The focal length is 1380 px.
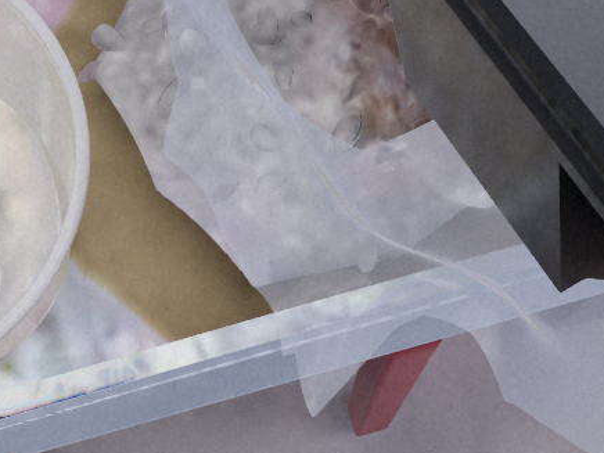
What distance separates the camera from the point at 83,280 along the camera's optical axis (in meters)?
0.589

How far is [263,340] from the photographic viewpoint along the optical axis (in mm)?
483

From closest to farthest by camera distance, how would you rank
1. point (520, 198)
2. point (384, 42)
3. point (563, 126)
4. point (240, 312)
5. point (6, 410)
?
point (563, 126)
point (520, 198)
point (6, 410)
point (384, 42)
point (240, 312)

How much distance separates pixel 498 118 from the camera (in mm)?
300

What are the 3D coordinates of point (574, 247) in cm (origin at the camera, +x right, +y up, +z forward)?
(6.2, -0.5, 31.9)

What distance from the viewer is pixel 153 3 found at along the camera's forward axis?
0.561 metres

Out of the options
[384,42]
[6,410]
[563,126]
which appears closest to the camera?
[563,126]

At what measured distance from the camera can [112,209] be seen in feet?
1.958

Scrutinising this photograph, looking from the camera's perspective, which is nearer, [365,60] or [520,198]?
[520,198]

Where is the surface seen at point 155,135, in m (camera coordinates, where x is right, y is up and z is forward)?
(-0.058, 0.036, 0.544)

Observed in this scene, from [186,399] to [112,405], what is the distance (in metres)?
0.046

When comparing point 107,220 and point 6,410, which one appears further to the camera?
point 107,220

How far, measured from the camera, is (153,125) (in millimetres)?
545

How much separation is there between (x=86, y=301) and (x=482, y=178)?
0.277 meters

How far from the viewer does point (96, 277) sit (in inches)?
23.20

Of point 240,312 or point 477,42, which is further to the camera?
point 240,312

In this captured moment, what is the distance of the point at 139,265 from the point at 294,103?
109 millimetres

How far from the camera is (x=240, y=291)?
0.589 metres

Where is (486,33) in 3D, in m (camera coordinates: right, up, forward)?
(0.037, 0.039, 0.278)

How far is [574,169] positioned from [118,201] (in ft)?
1.169

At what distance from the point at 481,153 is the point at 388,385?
0.607 meters

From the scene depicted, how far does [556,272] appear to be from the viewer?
0.333 metres

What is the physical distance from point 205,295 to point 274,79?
10.6 cm
